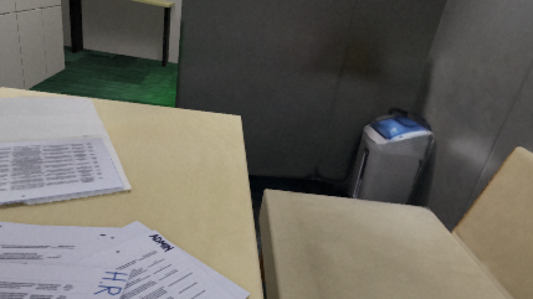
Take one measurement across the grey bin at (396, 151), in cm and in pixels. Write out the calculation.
Real size ≈ 37.9 cm
Edges: (357, 152), (420, 167)
Size in the image = √((420 - 357)² + (167 - 152)²) = 65 px
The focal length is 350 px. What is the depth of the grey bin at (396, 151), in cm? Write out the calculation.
Depth = focal length · real size / size in the image = 350 · 37.9 / 65 = 204.1 cm
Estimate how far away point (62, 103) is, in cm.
84.6
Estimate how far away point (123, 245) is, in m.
0.472
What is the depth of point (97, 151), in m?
0.682
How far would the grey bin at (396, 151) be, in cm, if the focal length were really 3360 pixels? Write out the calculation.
Depth = focal length · real size / size in the image = 3360 · 37.9 / 65 = 1959.1 cm
